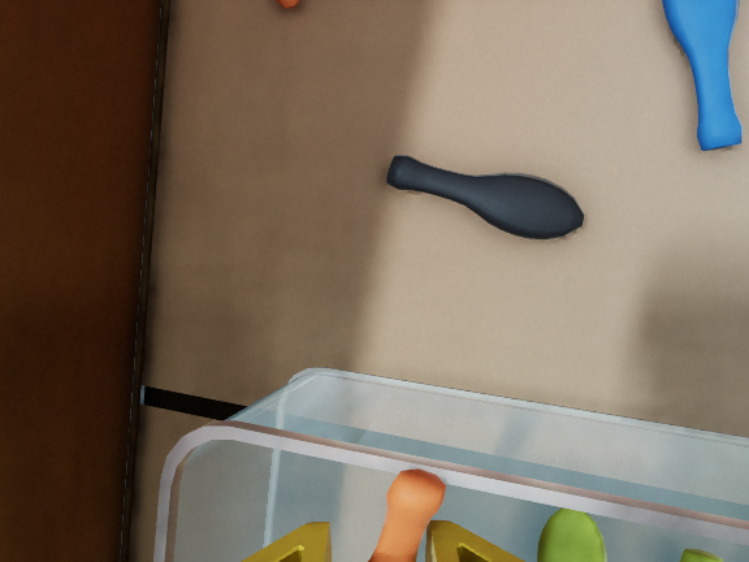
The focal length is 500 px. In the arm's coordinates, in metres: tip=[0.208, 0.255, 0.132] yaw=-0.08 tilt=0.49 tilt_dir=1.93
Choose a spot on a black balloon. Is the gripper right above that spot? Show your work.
Black balloon: pixel (485, 194)
Going straight down, the gripper lands at: (405, 461)
Gap right in the image ≈ 0.020 m
Gap up in the image ≈ 0.068 m
Image right, in the arm's axes = (cos(yaw), sin(yaw)) = (cos(-0.08), sin(-0.08)) = (0.997, -0.080)
Image up, in the arm's axes = (-sin(yaw), cos(yaw)) = (0.080, 0.997)
Move = gap right * image right + gap up * image up = 0.020 * (0.997, -0.080) + 0.068 * (0.080, 0.997) = (0.025, 0.066) m
Target = tip + move = (0.208, 0.255) + (0.025, 0.066) = (0.233, 0.321) m
Distance to move = sqrt(0.025^2 + 0.066^2) = 0.071 m
Lined up (within 0.02 m)? 0.071 >= 0.02, so no
